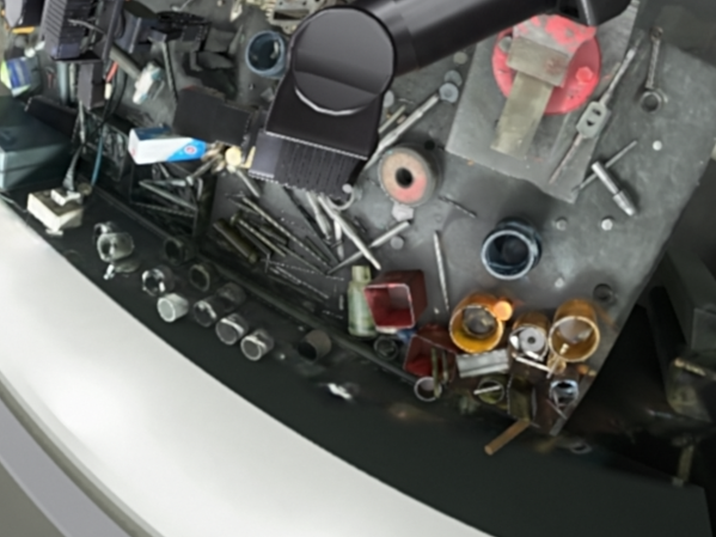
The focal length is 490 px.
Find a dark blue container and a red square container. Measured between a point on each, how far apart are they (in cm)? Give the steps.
Dark blue container: at (520, 255), depth ≈ 71.0 cm
Red square container: at (392, 297), depth ≈ 85.1 cm
Offset in the image plane ≈ 20.6 cm
Depth offset = 85.1 - 71.0 = 14.1 cm
Total distance = √(offset in the image plane² + depth offset²) = √(20.6² + 14.1²) = 25.0 cm
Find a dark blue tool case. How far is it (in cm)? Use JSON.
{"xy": [37, 154], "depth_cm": 94.0}
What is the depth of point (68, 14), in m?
0.498
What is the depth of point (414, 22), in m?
0.345
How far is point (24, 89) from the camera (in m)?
1.066
